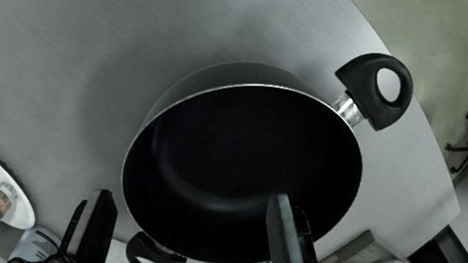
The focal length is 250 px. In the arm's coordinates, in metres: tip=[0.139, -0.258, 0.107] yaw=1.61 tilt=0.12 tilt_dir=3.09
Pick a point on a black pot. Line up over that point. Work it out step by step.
Black pot: at (182, 208)
Going straight down, the gripper lands at: (205, 75)
Error right in the picture ≈ -0.036 m
Error up in the picture ≈ -0.185 m
Picture right, in the arm's axes = (cos(yaw), sin(yaw)) = (cos(1.61), sin(1.61)) = (-0.039, 0.999)
Picture up, in the arm's axes = (-sin(yaw), cos(yaw)) = (-0.999, -0.039)
Move = error right · picture right + error up · picture up = -0.036 · (-0.039, 0.999) + (-0.185) · (-0.999, -0.039) = (0.186, -0.029) m
New position = tip + move = (0.139, -0.258) + (0.186, -0.029) = (0.325, -0.287) m
Distance to move = √(0.186² + (-0.029)²) = 0.188 m
Lined up already (within 0.02 m)? 0.188 ≥ 0.02, so no
